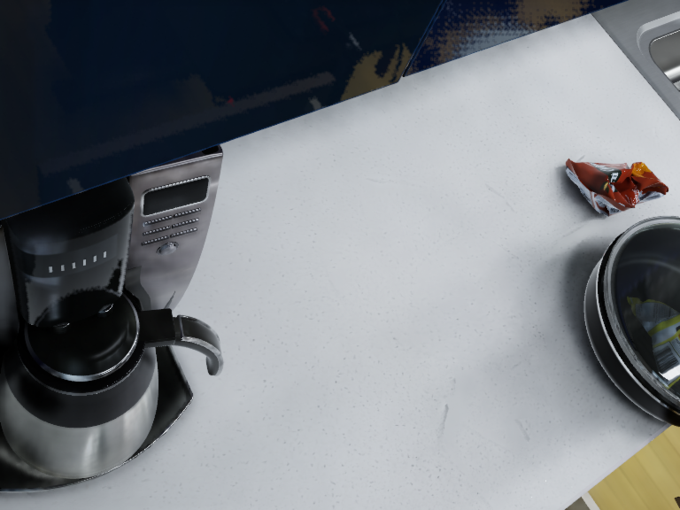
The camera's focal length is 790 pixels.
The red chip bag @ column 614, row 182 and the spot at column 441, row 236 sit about 27.1 cm from each other.
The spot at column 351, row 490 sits 82.2 cm from the camera.
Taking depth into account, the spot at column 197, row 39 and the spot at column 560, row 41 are 114.6 cm apart.
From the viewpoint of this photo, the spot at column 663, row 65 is 147.9 cm away.
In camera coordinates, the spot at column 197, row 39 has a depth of 22.1 cm.
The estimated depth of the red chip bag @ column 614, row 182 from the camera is 108.7 cm.
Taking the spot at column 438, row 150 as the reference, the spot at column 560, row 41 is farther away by 18.4 cm.
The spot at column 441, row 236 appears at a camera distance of 101.0 cm.
